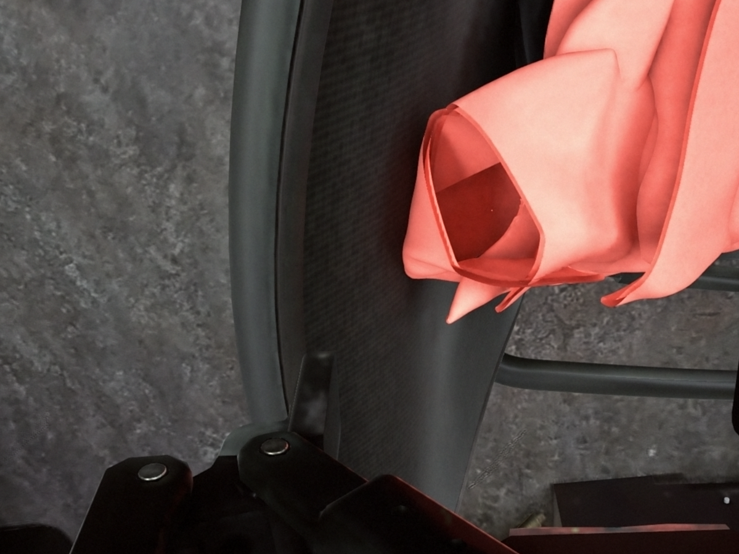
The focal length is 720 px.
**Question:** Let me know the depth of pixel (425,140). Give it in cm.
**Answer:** 27.3 cm

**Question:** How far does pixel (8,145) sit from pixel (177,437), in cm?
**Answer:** 72.6 cm

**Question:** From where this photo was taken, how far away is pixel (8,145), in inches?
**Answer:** 49.2 in

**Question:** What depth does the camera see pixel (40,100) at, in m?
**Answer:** 1.204 m

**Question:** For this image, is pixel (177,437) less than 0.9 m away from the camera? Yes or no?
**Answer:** no

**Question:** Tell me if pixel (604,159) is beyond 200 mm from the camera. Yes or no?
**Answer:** yes

